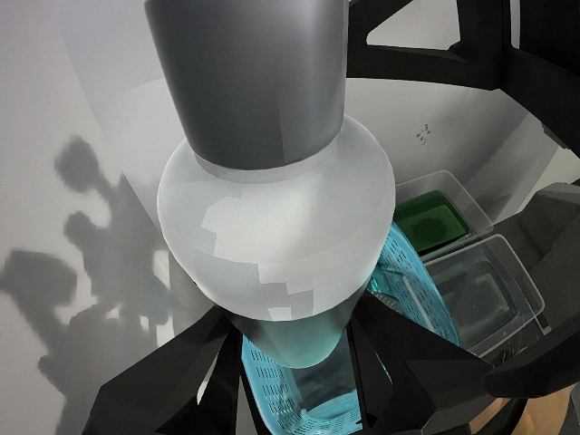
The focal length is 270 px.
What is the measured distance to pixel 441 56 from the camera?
0.233ft

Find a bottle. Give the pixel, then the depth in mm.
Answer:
(312,220), 38 mm

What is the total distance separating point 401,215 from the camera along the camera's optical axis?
38.6cm

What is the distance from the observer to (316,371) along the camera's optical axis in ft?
0.832

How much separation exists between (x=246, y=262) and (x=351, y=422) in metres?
0.241

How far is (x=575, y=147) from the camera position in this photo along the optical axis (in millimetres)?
52

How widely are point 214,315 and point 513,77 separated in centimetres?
14.3

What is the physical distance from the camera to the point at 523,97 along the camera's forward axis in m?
0.070

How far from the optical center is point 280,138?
3.2 cm

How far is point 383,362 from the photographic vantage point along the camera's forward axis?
0.205 feet

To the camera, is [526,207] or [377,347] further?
[526,207]

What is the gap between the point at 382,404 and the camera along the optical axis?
3.08 inches

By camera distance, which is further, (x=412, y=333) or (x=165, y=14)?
(x=412, y=333)

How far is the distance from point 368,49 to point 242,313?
0.077 m

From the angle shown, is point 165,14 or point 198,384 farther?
point 198,384

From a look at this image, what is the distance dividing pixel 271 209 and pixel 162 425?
4.9cm

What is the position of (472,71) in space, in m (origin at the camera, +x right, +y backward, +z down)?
(0.068, -0.075, -0.054)

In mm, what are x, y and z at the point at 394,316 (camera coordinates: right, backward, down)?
(30, -71, 29)
